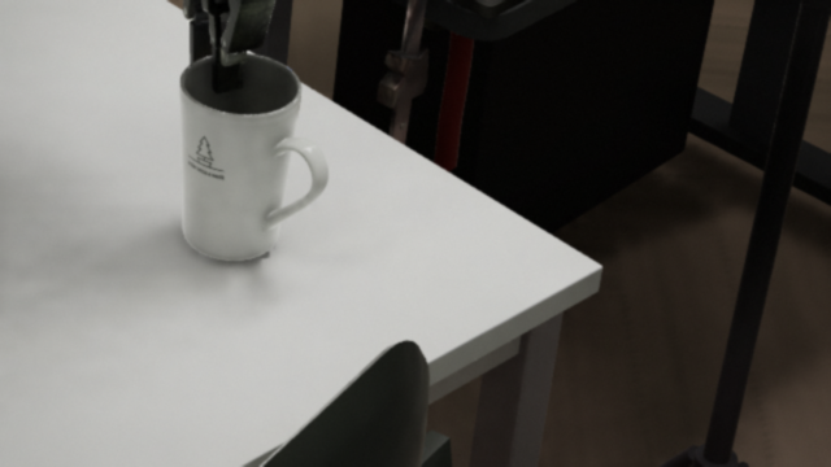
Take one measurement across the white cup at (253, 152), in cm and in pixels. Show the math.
Real span: about 14.3 cm
Opposite edges: (251, 54), (256, 256)
Apparent span = sqrt((256 - 251)^2 + (256 - 54)^2) = 202 px
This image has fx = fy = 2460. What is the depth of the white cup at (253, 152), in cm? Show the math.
Distance = focal length * real span / apparent span = 2460 * 14.3 / 202 = 174.1 cm
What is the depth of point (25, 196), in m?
1.788
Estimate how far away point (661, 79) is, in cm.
312.1
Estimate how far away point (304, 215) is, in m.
1.804
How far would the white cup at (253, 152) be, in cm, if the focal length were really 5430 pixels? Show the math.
Distance = focal length * real span / apparent span = 5430 * 14.3 / 202 = 384.4 cm
